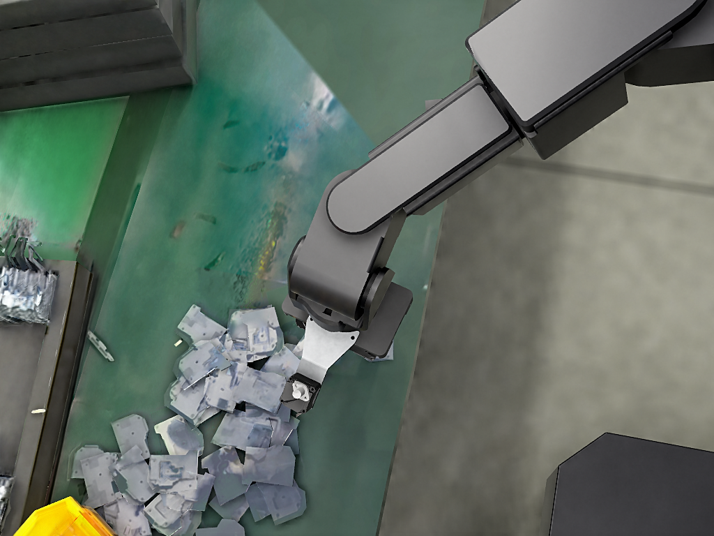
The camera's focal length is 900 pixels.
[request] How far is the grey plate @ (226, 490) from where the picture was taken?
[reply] approximately 88.7 centimetres
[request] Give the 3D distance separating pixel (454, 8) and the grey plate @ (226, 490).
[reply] approximately 59.2 centimetres
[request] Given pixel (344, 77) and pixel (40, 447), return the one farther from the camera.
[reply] pixel (344, 77)
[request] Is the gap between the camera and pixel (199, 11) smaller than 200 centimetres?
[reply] yep
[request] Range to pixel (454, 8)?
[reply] approximately 104.3 centimetres
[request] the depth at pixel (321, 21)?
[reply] approximately 105.7 centimetres
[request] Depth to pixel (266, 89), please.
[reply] approximately 103.4 centimetres
